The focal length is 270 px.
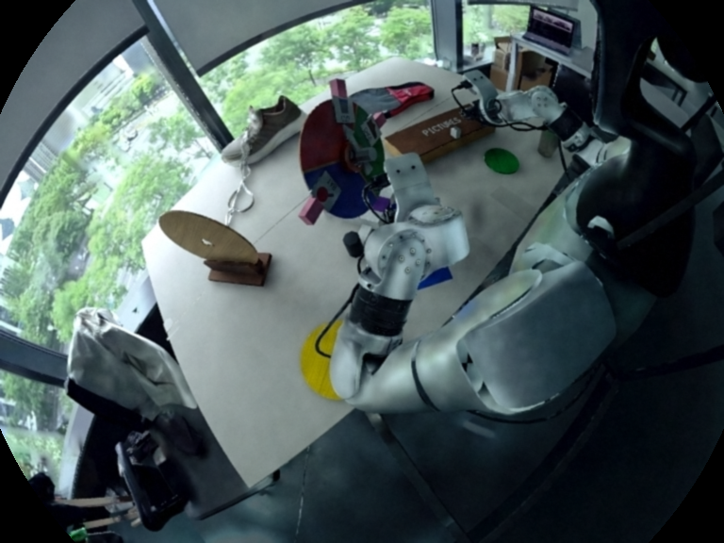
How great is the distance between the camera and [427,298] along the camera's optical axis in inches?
17.49

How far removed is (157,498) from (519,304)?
116.8 centimetres

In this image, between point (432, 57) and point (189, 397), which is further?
point (432, 57)

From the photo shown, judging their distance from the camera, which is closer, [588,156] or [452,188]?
[588,156]

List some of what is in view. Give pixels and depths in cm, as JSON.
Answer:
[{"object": "laptop", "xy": [543, 27], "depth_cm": 89.5}, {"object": "jacket", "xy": [150, 381], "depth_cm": 61.6}, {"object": "brown shoe", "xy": [270, 130], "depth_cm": 65.1}]

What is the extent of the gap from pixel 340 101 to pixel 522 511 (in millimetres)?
1434

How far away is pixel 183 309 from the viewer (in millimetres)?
532

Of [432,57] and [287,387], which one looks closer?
[287,387]

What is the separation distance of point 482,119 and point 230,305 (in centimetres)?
63.8

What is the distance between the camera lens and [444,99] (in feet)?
2.20

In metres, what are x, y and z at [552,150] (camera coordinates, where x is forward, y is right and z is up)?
(0.491, 0.454, 0.288)

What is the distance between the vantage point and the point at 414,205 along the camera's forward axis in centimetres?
32.4

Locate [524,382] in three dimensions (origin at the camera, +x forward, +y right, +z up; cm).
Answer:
(12.4, 9.0, -6.1)

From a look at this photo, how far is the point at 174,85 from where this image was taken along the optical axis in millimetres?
596

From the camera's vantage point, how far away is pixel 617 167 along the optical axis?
128 millimetres

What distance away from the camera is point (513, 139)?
22.12 inches

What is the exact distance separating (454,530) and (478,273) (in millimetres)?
1054

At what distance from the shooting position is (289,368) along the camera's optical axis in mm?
437
